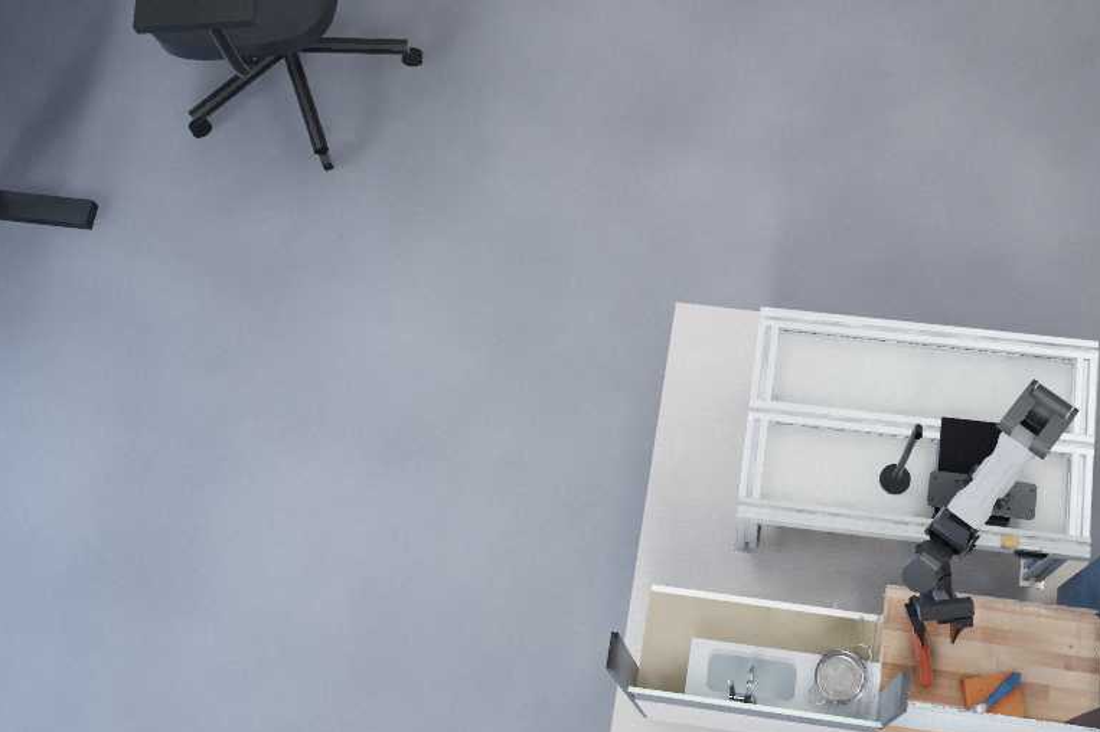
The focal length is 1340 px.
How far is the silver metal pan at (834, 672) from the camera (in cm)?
241.7
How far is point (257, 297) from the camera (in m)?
3.32
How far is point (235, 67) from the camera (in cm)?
295.5
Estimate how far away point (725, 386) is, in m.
3.17
